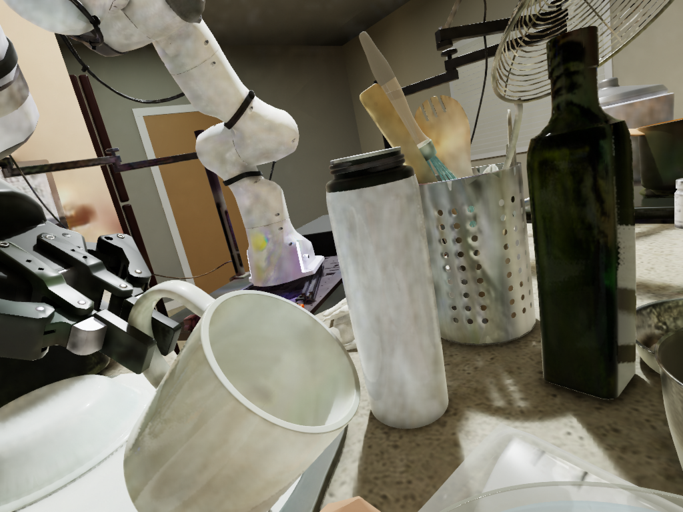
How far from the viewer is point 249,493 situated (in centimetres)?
17.4

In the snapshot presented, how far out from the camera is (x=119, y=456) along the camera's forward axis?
33.3cm

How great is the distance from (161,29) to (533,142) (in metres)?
0.593

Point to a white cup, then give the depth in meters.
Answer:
(281, 413), 0.254 meters

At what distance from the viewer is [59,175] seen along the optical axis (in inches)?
56.18

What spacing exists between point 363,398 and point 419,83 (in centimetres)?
79.2

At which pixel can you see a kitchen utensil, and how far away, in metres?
[390,89], 0.378 metres

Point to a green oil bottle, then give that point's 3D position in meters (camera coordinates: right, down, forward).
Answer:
[591, 344], at (0.189, 0.067, 0.284)

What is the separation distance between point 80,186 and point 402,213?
1.628 m

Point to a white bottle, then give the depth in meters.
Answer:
(362,196), 0.255 meters

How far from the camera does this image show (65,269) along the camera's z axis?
223 millimetres

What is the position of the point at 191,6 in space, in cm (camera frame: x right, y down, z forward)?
(-22.9, -38.0, 56.8)

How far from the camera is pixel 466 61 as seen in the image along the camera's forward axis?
0.827 metres

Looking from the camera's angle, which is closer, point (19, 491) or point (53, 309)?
point (53, 309)

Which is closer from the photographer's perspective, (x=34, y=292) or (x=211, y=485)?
(x=211, y=485)

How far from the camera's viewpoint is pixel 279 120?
0.792 m

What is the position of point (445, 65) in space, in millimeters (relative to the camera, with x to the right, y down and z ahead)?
(237, -432, 848)

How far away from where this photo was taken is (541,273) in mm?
297

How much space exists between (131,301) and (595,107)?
0.327m

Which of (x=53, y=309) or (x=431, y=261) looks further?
(x=431, y=261)

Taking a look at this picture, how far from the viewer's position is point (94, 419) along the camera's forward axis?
349mm

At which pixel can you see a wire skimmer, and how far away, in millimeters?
(515, 13), 235 millimeters
